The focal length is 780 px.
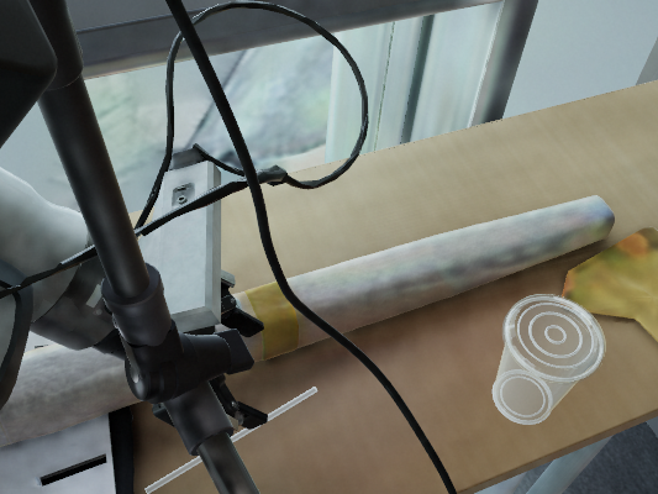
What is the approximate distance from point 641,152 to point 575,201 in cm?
20.6

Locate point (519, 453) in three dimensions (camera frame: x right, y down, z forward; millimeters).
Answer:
(191, 208, 776)

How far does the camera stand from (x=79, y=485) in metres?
0.713

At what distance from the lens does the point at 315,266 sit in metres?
0.910

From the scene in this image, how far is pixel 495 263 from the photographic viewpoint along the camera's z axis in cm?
88.6

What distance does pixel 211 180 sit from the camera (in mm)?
564

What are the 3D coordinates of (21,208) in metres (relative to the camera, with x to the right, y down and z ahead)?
(-0.190, -0.024, 0.484)

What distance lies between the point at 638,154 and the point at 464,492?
568mm

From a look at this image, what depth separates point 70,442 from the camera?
29.03 inches

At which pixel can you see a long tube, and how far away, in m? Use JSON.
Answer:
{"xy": [406, 282], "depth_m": 0.846}

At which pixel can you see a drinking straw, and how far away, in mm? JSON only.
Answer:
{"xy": [180, 469], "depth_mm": 738}

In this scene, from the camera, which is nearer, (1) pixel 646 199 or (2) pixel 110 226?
(2) pixel 110 226

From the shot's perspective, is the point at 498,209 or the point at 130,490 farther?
the point at 498,209

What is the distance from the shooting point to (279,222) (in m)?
0.949

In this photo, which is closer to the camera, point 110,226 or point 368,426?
point 110,226

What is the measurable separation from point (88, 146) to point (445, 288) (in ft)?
2.093

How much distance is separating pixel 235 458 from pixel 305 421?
1.354ft

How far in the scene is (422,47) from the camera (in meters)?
1.260

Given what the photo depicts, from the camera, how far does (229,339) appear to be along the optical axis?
0.418m
